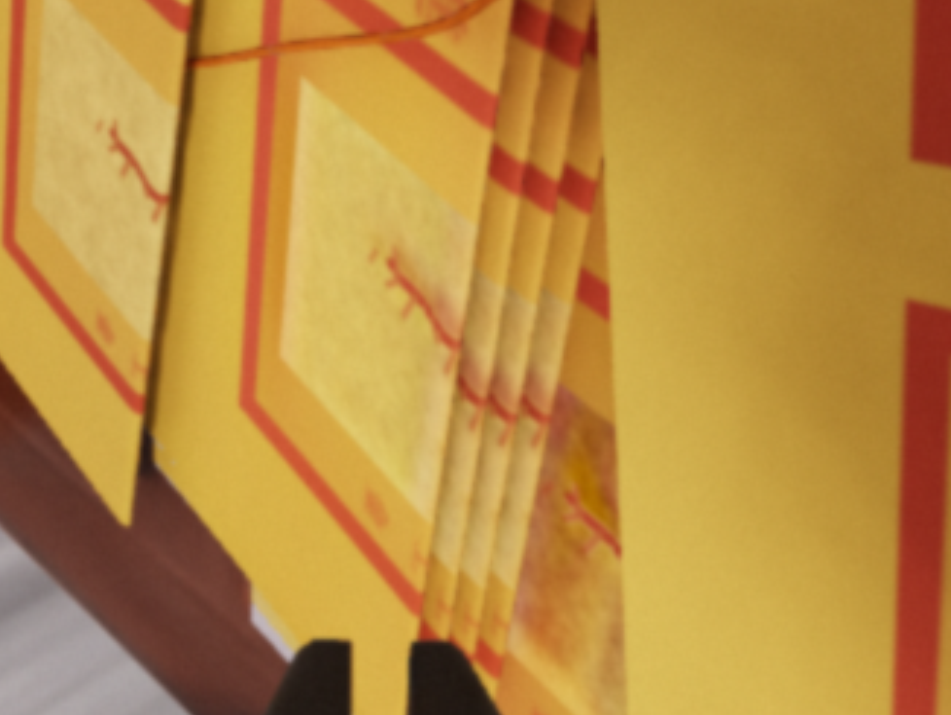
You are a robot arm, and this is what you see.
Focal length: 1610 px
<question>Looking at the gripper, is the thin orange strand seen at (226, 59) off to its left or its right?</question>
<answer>Left.</answer>
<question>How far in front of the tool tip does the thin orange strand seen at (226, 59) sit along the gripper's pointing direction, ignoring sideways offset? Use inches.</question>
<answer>8.8in.</answer>
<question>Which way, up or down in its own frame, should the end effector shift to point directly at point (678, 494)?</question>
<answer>Down.</answer>
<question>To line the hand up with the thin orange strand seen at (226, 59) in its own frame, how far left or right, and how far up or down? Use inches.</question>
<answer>1.2in to the left; 1.8in down.</answer>
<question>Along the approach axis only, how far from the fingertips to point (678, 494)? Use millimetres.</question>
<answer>128mm.</answer>
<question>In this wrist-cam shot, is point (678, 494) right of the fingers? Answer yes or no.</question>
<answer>Yes.</answer>
